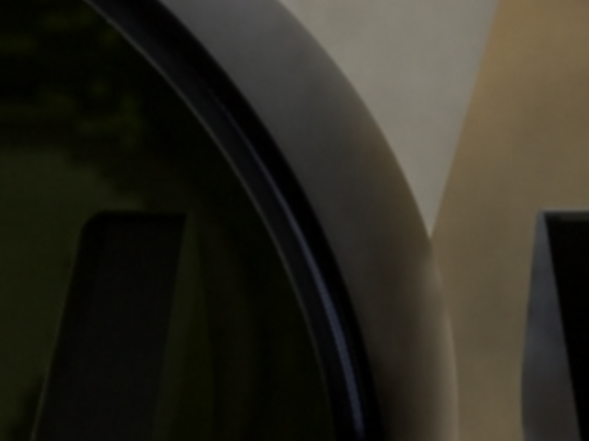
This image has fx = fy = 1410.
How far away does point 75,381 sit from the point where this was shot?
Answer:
80 millimeters
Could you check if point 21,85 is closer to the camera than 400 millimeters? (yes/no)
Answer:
yes
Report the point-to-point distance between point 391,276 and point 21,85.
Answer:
99 millimeters
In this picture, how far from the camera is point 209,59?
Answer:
81 millimeters
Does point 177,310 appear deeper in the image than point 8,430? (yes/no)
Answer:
no
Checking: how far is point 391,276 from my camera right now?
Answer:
95 millimeters
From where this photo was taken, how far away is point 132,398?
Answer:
79 millimeters
